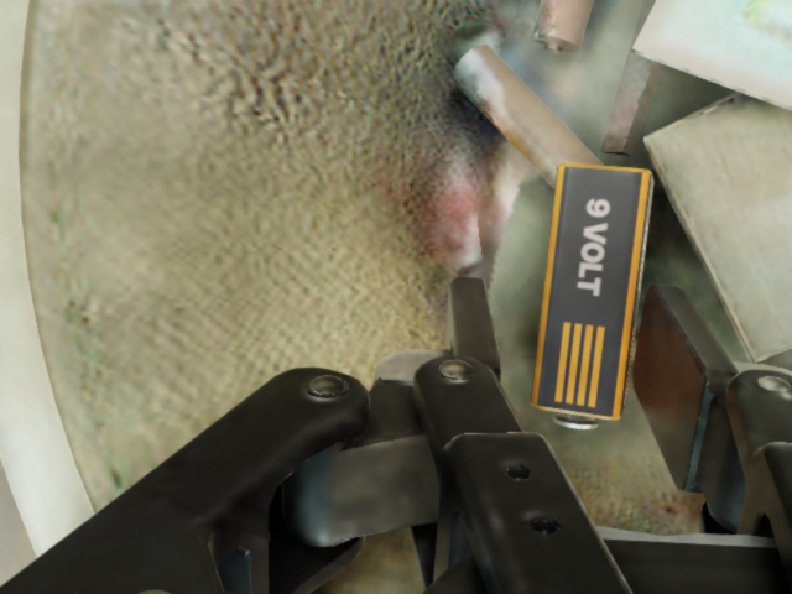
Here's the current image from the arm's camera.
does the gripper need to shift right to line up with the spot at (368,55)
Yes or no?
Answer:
No
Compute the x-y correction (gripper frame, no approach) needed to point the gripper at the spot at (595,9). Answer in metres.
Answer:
0.009 metres right, 0.054 metres up
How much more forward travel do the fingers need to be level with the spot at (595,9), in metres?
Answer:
0.040 metres
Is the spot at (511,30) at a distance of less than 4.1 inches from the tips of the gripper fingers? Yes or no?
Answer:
Yes
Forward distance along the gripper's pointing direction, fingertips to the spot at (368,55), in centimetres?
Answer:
2.3 centimetres
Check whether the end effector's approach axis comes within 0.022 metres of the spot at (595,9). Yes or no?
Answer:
No
